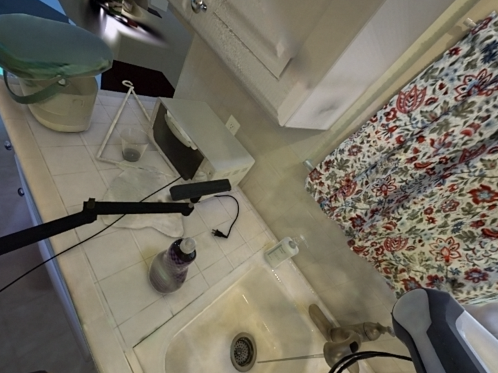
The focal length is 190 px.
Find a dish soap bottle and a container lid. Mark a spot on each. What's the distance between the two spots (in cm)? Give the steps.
Dish soap bottle: pixel (166, 268), depth ≈ 42.8 cm
Container lid: pixel (47, 43), depth ≈ 50.8 cm
Difference in the image plane ≈ 65.7 cm
Depth difference = 50.8 − 42.8 = 8.0 cm
Straight-line distance = √(difference in the image plane² + depth difference²) = √(65.7² + 8.0²) = 66.2 cm
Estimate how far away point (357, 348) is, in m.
0.514
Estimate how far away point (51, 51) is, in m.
0.505
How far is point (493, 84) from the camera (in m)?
0.389
